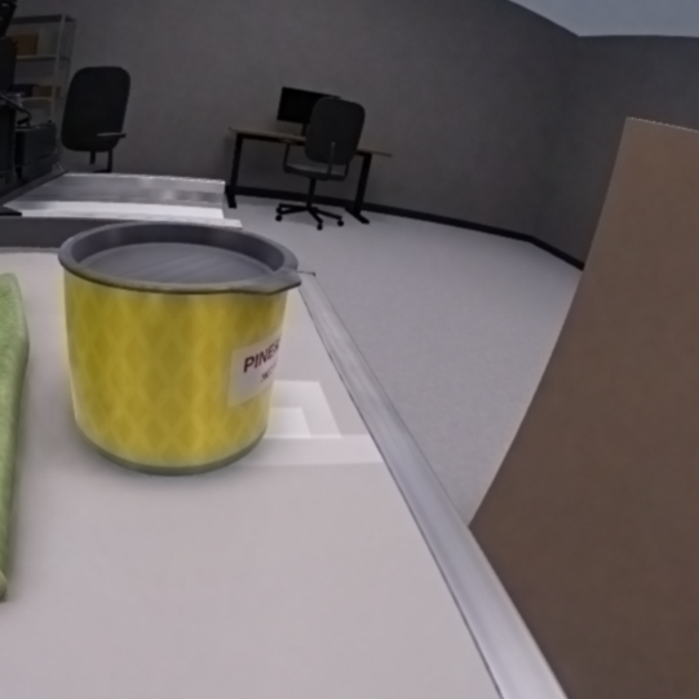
Q: Taking depth into account, what's the distance between pixel (92, 561) and the grey topped can near (141, 366)? A rough figure will do.
A: 2 in
Q: What depth does the camera see pixel (279, 465) at? A rough figure will do.
A: 5 in
Q: Which is more close to camera, pixel (52, 505) or pixel (40, 128)?
A: pixel (52, 505)
Q: Please report the distance between the lens and pixel (287, 638). A rough figure will do.
A: 3 in
Q: Depth estimate for the grey topped can near (141, 366), please. A rough figure will do.
A: 4 in
